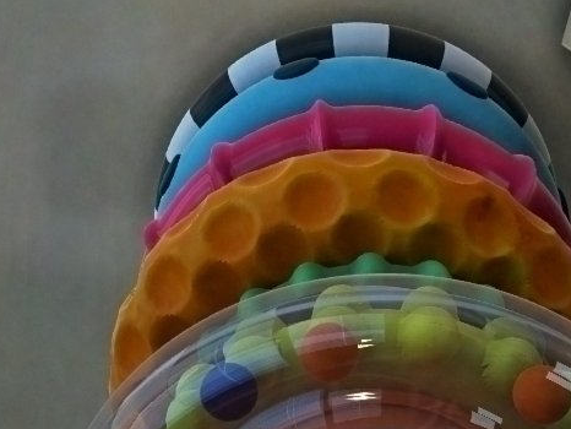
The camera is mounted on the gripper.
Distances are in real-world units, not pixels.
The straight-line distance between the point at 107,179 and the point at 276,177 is 11 centimetres.
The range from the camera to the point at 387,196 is 13 centimetres.
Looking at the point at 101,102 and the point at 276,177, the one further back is the point at 101,102.
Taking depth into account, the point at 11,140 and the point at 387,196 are 14 centimetres apart.
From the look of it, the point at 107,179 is 24 centimetres from the camera.
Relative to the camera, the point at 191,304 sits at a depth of 13 centimetres.
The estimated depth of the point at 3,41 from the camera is 23 centimetres.
